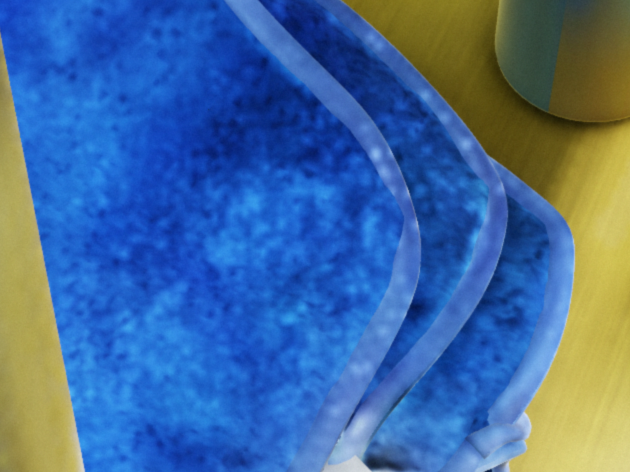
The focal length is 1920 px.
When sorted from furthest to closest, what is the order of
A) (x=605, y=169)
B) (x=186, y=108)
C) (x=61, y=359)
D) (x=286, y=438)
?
1. (x=605, y=169)
2. (x=186, y=108)
3. (x=286, y=438)
4. (x=61, y=359)

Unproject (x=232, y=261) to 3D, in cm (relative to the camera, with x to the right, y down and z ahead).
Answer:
(-1.9, 0.6, 44.5)

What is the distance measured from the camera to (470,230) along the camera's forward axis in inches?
18.41

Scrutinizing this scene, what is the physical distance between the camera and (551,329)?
18.12 inches

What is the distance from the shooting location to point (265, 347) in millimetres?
434

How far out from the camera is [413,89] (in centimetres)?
49.2

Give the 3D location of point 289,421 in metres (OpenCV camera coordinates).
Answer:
(-0.006, 0.041, 0.426)

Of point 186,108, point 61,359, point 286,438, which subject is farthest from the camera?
point 186,108

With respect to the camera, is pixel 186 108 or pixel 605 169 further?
pixel 605 169

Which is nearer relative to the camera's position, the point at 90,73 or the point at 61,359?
the point at 61,359

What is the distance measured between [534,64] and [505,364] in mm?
112

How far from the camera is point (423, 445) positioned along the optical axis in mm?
435

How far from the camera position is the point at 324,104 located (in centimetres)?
46.8

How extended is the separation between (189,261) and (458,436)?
7.4cm

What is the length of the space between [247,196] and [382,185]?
3.3cm

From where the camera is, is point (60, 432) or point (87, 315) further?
point (87, 315)

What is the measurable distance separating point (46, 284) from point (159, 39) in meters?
0.30

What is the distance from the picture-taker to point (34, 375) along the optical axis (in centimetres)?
16.9

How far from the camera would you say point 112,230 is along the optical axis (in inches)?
17.34

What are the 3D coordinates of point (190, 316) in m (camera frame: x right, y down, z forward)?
(-0.028, 0.018, 0.434)

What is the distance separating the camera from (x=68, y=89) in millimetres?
448

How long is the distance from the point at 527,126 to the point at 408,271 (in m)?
0.11
